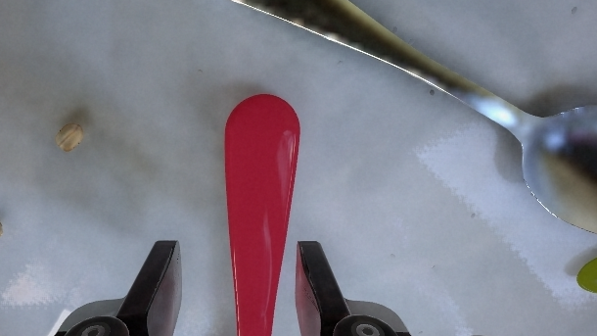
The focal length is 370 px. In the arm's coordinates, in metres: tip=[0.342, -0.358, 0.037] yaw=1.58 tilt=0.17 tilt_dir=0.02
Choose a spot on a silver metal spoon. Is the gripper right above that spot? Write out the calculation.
Silver metal spoon: at (571, 154)
Going straight down, the gripper lands at: (236, 257)
Gap right in the picture ≈ 0.103 m
Gap up in the picture ≈ 0.033 m
Picture right, in the arm's axes = (cos(yaw), sin(yaw)) = (cos(1.58), sin(1.58)) = (-0.009, 1.000)
Picture up, in the arm's axes = (-sin(yaw), cos(yaw)) = (-1.000, -0.009)
Move = gap right × picture right + gap up × picture up = 0.103 × (-0.009, 1.000) + 0.033 × (-1.000, -0.009) = (-0.034, 0.103) m
Target = tip + move = (0.342, -0.358) + (-0.034, 0.103) = (0.308, -0.255) m
Length of the move = √((-0.034)² + 0.103²) = 0.108 m
Lined up (within 0.02 m)? 0.108 ≥ 0.02, so no
